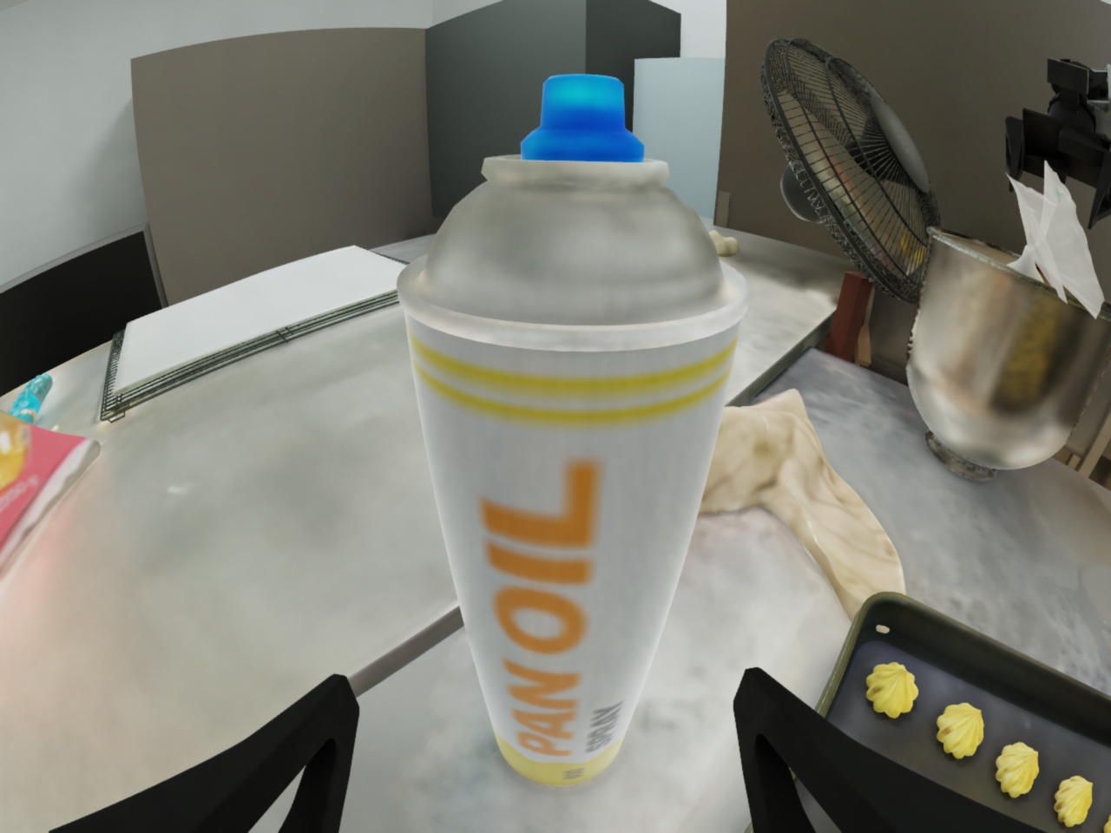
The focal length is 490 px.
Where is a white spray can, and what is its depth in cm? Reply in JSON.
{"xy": [567, 508], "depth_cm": 8.0}
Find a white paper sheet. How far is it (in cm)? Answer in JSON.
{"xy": [248, 314], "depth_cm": 66.8}
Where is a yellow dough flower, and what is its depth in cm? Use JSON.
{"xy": [884, 684], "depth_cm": 19.4}
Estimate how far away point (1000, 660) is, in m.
0.180
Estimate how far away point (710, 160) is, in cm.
160.2
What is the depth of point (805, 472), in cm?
34.3
